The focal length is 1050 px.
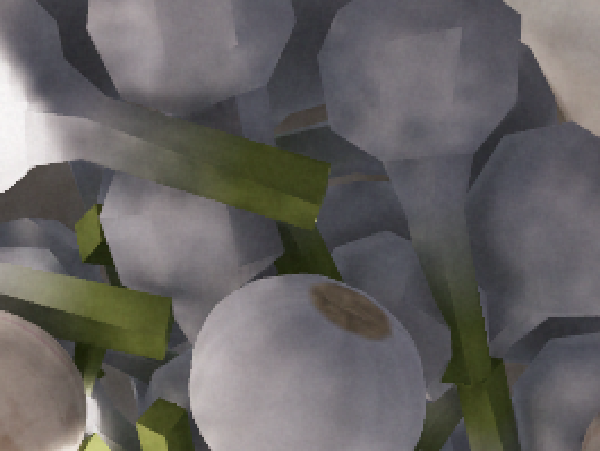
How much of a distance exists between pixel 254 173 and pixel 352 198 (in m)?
0.06

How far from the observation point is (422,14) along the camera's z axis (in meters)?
0.21

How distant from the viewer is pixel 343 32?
8.60 inches

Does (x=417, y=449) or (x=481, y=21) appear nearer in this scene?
(x=481, y=21)

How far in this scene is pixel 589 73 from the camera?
252 millimetres

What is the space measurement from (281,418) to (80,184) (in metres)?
0.10

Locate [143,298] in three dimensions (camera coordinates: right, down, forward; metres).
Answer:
(-0.032, 0.015, 0.215)

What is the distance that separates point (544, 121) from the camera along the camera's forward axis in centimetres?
25.7

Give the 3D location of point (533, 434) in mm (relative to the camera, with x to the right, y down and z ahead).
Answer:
(55, 49, 249)

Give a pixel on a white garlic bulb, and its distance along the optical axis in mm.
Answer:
[272, 363], 187 mm

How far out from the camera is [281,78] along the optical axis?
0.799ft

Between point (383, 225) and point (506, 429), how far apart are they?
0.183ft

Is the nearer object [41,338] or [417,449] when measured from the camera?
[41,338]

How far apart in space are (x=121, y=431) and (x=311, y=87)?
90 mm

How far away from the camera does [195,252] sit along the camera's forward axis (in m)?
0.21

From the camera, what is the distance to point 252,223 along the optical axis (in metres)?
0.22

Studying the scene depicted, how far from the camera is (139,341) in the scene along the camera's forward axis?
0.21 metres

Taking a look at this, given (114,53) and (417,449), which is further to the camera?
(417,449)
